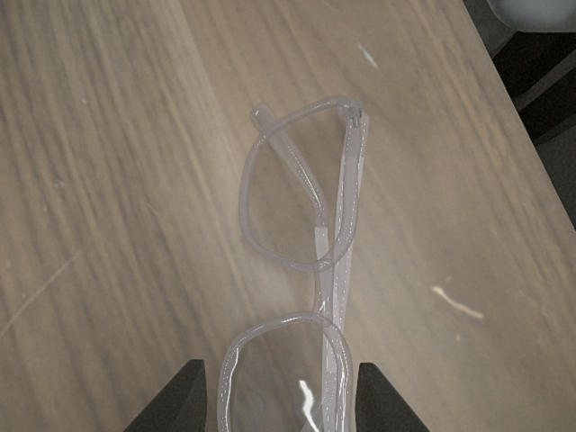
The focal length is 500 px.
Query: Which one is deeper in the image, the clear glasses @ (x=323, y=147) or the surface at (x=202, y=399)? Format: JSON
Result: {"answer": "clear glasses @ (x=323, y=147)"}
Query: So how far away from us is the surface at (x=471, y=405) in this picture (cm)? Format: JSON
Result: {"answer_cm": 17.7}
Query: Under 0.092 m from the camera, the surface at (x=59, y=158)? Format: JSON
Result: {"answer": false}
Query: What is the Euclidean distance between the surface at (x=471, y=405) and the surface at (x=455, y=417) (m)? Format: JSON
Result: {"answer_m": 0.007}
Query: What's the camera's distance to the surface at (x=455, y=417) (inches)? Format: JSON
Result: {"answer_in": 6.9}
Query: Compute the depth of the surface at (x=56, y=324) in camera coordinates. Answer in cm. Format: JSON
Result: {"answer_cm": 17.9}
